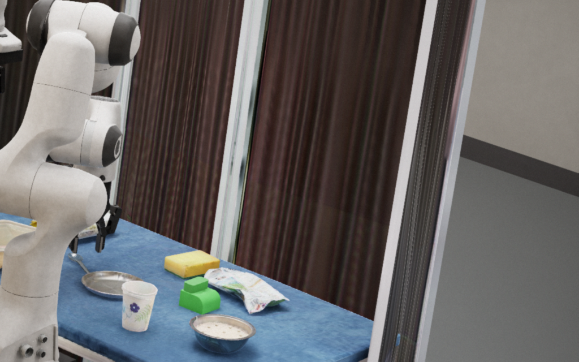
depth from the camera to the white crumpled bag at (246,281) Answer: 14.7 feet
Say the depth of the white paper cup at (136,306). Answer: 13.7 feet
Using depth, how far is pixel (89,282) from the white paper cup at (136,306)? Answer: 0.9 feet
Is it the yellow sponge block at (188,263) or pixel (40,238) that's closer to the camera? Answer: Pixel (40,238)
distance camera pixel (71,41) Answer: 12.6 feet
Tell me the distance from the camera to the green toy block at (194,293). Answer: 14.2 feet
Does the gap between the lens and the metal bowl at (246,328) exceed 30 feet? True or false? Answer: False
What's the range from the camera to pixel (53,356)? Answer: 12.9 feet
